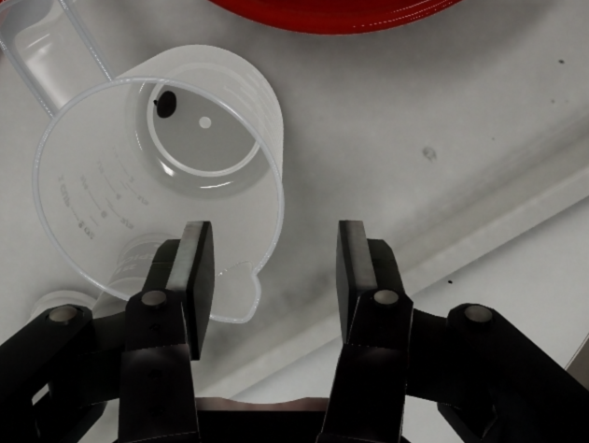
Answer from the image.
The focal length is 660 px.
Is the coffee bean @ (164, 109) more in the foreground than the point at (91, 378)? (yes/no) No
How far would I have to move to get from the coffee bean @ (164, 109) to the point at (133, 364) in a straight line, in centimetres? About 17.9cm
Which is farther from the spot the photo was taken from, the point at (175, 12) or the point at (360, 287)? The point at (175, 12)
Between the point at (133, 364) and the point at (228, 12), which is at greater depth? The point at (228, 12)
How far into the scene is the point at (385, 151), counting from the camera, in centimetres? About 28.8cm
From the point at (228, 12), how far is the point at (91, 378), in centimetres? About 17.4cm
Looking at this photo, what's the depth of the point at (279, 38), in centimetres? About 26.9cm
